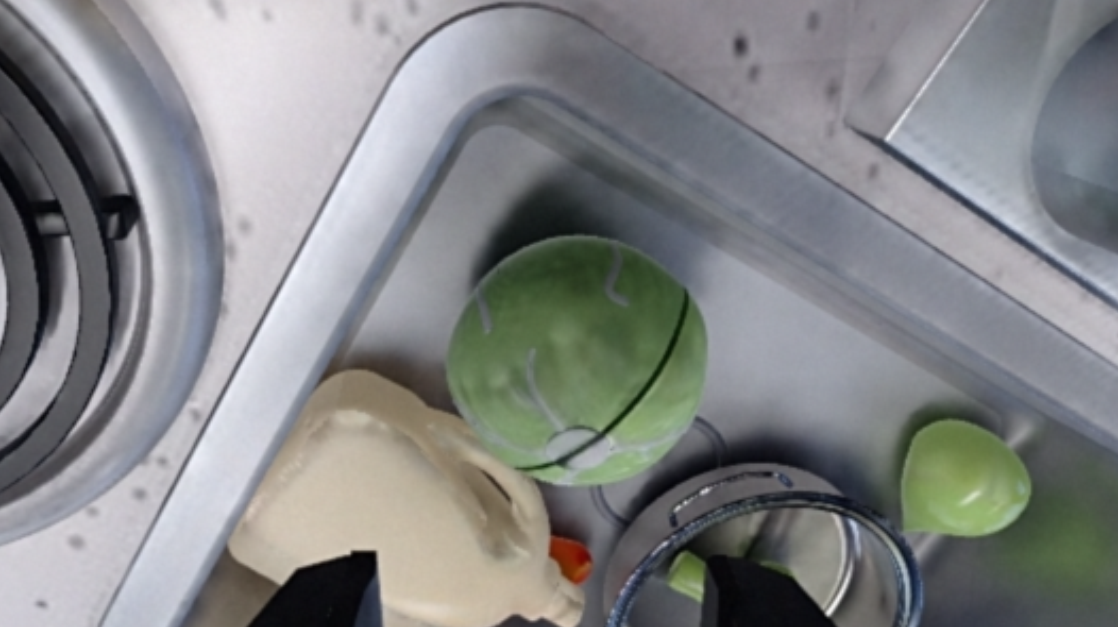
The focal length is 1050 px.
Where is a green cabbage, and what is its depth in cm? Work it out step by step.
Pixel: (581, 317)
Edge pixels: (490, 272), (669, 450)
Span in the image = √((669 − 490)² + (450 − 272)²) = 252 px
Real span ≈ 6.1 cm
Distance = focal length × real span ÷ span in the image = 1050 × 6.1 ÷ 252 = 25.4 cm
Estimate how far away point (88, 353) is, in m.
0.188
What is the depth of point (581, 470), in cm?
25.0
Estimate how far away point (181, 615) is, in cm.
23.6
